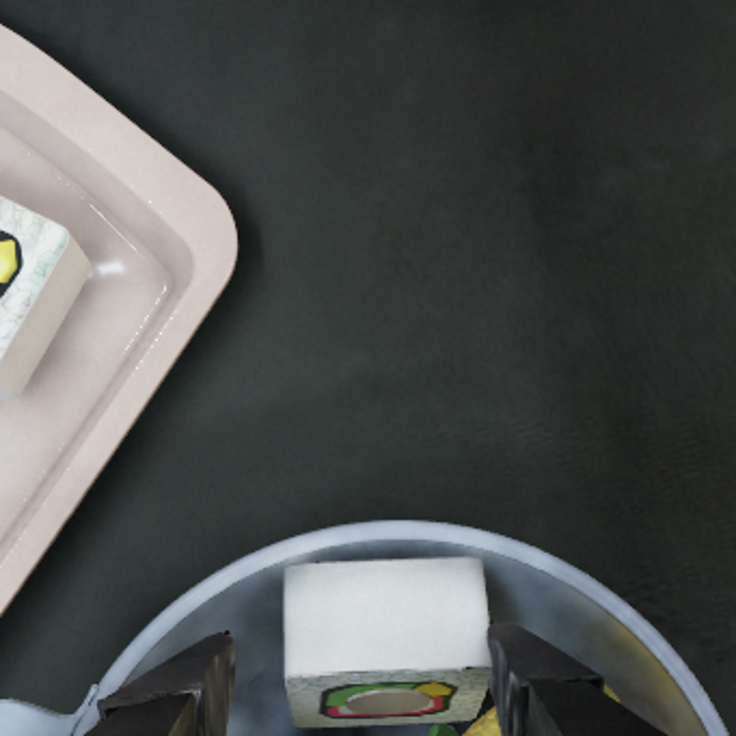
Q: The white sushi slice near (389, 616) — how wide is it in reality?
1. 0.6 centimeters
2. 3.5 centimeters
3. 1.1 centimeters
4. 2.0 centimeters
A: 2
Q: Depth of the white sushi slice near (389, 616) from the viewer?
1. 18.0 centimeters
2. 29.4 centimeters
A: 1
